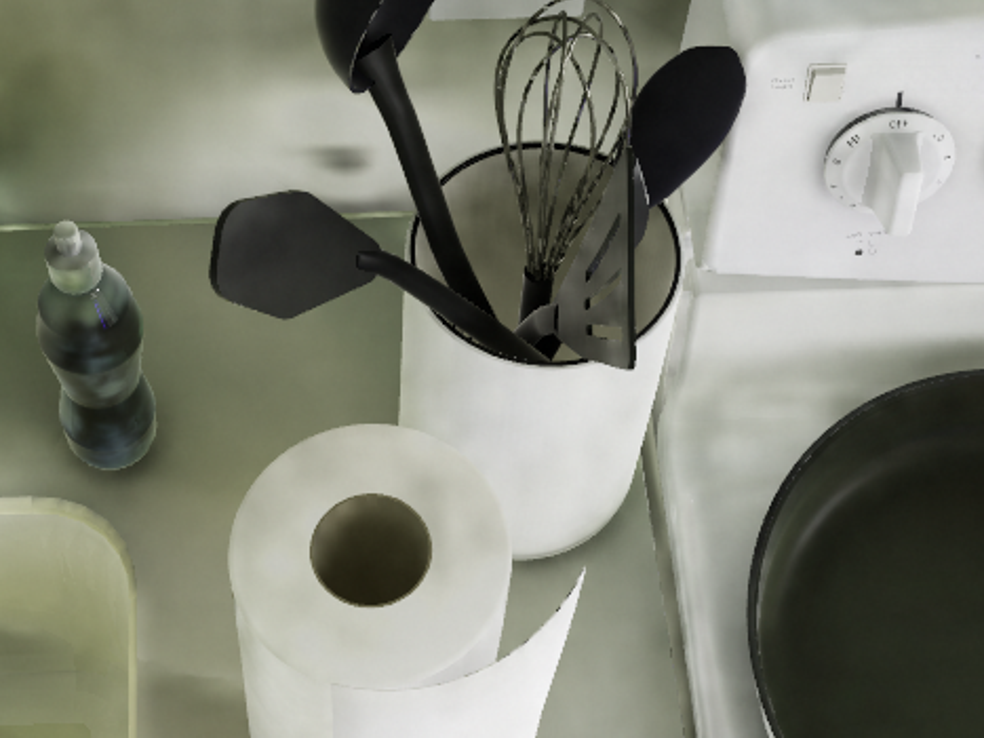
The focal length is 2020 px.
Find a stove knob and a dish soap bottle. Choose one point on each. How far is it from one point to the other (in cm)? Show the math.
Stove knob: pixel (883, 178), depth ~ 81.9 cm
Dish soap bottle: pixel (110, 336), depth ~ 87.9 cm
Difference across the image ~ 33.0 cm
Depth difference = 87.9 - 81.9 = 6.0 cm
Distance = sqrt(difference across the image**2 + depth difference**2) = sqrt(33.0**2 + 6.0**2) = 33.5 cm
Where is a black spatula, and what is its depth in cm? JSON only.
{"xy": [281, 266], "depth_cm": 72.3}
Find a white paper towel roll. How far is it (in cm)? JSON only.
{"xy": [409, 568], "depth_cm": 69.5}
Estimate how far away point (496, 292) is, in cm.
95.7
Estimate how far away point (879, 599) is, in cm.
93.8
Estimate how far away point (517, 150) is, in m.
0.829
